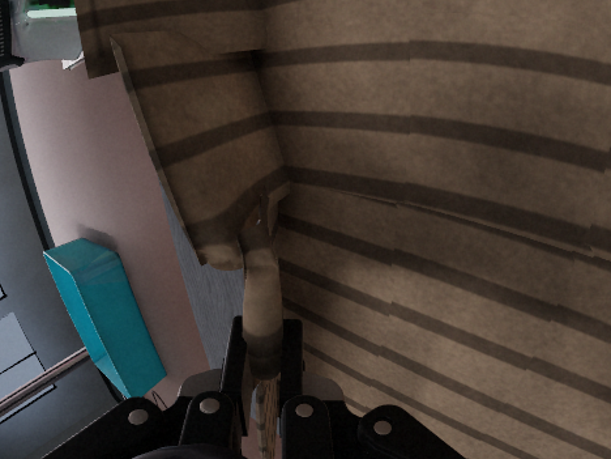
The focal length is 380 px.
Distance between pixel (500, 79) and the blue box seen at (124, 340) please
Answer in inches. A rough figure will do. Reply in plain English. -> The Euclidean distance from pixel (500, 79) to the blue box seen at (124, 340) measures 29 inches.
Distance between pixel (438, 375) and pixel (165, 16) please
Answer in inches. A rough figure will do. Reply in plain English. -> The Euclidean distance from pixel (438, 375) to pixel (165, 16) measures 7 inches.
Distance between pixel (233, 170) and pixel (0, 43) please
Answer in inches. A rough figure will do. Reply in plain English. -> The Euclidean distance from pixel (233, 170) to pixel (0, 43) measures 17 inches.
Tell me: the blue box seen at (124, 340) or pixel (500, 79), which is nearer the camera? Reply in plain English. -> For the blue box seen at (124, 340) versus pixel (500, 79), closer to the camera is pixel (500, 79).
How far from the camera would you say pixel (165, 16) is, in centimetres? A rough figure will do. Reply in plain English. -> Measured from the camera, pixel (165, 16) is 12 centimetres away.
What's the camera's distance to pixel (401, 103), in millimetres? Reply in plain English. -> From where the picture was taken, pixel (401, 103) is about 124 millimetres away.
